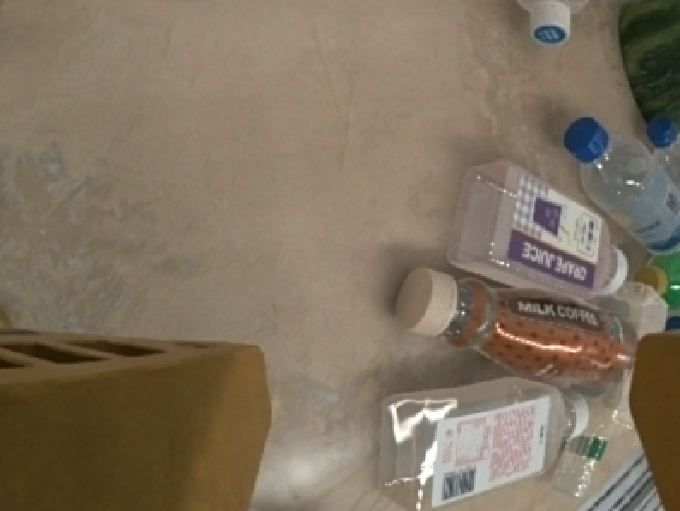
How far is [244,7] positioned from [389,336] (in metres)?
0.20

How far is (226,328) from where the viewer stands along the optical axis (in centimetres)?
22.9

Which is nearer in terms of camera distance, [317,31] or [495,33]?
[317,31]

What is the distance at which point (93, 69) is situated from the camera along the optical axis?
195 mm

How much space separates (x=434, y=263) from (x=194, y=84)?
0.555 feet

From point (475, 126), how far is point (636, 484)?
0.46 meters

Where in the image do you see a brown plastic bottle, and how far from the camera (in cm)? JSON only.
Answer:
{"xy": [588, 340], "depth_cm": 26.5}

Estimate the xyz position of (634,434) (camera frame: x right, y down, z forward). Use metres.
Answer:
(0.289, 0.198, 0.405)

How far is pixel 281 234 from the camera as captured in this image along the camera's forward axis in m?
0.24

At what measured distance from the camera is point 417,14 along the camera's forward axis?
277 mm

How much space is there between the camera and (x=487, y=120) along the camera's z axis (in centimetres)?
30.5

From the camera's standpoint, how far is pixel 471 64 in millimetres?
299

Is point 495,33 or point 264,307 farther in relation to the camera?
point 495,33

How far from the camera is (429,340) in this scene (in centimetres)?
28.4

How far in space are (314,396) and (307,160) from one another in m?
0.12

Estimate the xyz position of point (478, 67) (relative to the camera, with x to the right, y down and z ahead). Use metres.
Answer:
(0.095, -0.129, 0.302)

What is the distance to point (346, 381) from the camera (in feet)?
0.85
